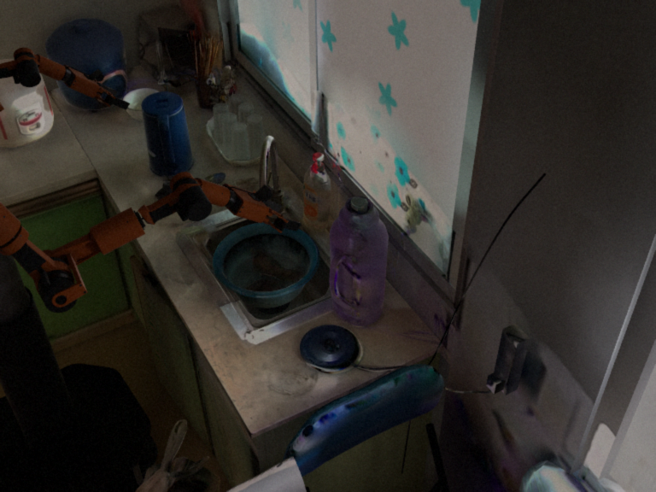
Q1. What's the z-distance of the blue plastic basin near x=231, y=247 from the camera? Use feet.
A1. Around 8.4 feet.

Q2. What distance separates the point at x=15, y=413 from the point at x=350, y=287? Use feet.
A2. Around 3.3 feet.

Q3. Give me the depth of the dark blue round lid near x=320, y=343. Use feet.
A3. Around 7.3 feet.

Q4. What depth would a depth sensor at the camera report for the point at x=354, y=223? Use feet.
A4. Around 6.8 feet.

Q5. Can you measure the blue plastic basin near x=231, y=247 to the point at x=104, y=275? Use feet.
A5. Around 2.6 feet.

